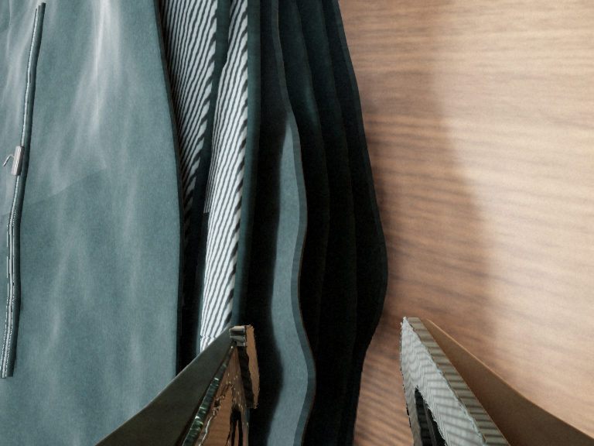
### How far is the spot at (547,120) from me, looking through this camera?
[A] 10.1 in [B] 4.9 in
B

### Next, the distance between the spot at (547,120) and the spot at (61,196).
[A] 8.9 in [B] 5.7 in
B

### I'm wondering how far the spot at (450,280) is from the spot at (47,11).
[A] 2.9 in [B] 6.3 in [C] 13.7 in [D] 29.7 in
B

### dist the spot at (75,195) to the spot at (463,205)?
[A] 4.6 in [B] 3.0 in
A

### Say the depth of the spot at (450,280).
[A] 2.8 in [B] 1.5 in [C] 5.2 in [D] 9.8 in
C

